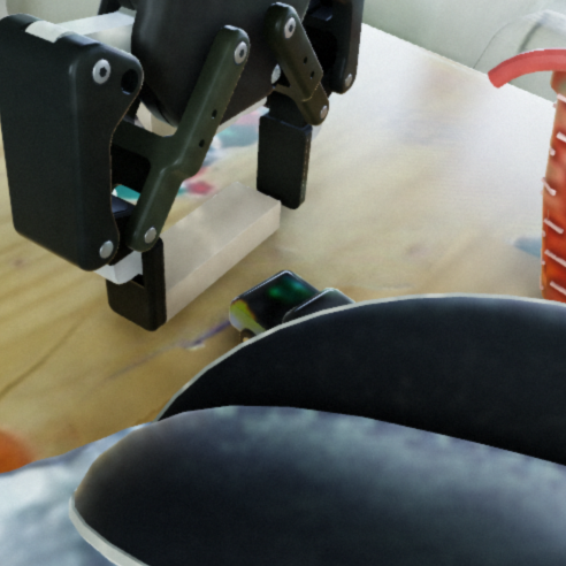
**Question:** Give me the depth of the block at column 190, row 244.
**Answer:** Roughly 250 millimetres.

**Question:** Does the gap between the lens and the point at column 509, row 189 exceed 150 millimetres? True or false?
**Answer:** true

**Question:** Estimate the distance between the camera and the point at column 434, row 250.
**Answer:** Around 283 millimetres.

**Question:** Any idea how far the block at column 190, row 244 is from the point at column 561, row 451?
**Answer:** Roughly 159 millimetres.

**Question:** Tell me the distance between the camera and the point at column 224, row 305.
**Answer:** Around 248 millimetres.

**Question:** What depth would a depth sensor at the camera report for the point at column 561, row 451?
**Answer:** That's 128 millimetres.

**Question:** Looking at this photo, is the point at column 414, row 528 or the point at column 476, row 75 farther from where the picture was taken?
**Answer:** The point at column 476, row 75 lies farther out.

